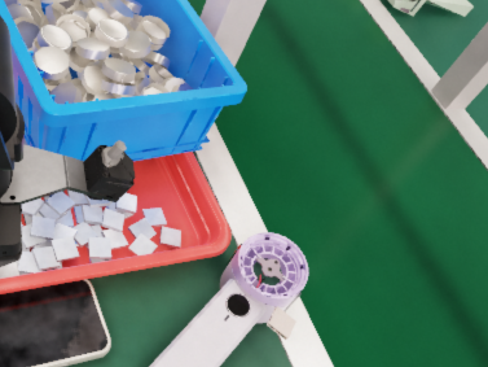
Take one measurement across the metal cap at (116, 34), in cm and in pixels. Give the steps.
Actual size ≈ 3.2 cm
Endpoints: (97, 25), (127, 40)
Apparent size = sqrt((127 - 97)^2 + (40 - 25)^2) = 34 px
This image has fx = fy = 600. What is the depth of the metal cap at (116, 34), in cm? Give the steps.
Distance from the camera = focal length * actual size / apparent size = 600 * 3.2 / 34 = 56.5 cm
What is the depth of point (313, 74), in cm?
82.2
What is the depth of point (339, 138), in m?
0.76
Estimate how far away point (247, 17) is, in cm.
59.4
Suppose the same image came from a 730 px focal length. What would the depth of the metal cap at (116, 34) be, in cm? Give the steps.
Distance from the camera = focal length * actual size / apparent size = 730 * 3.2 / 34 = 68.7 cm
